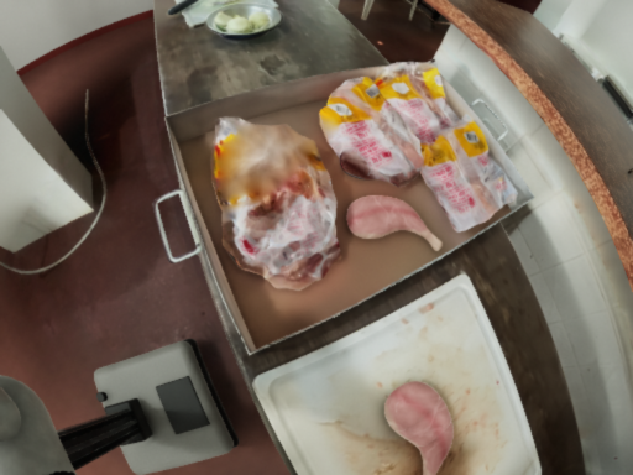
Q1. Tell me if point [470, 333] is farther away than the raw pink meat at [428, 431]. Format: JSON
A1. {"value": true}

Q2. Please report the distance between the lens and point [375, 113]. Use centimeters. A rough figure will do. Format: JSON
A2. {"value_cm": 54}

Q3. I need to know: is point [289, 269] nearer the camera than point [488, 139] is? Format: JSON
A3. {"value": true}

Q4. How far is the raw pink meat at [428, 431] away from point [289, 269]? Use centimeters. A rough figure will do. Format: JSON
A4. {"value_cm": 32}

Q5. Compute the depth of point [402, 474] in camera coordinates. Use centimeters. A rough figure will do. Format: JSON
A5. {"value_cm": 35}

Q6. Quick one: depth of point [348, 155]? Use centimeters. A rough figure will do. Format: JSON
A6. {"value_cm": 50}

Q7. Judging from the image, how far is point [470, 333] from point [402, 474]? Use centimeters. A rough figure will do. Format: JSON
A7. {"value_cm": 26}

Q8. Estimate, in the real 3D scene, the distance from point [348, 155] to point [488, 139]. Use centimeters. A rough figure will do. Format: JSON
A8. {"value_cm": 34}

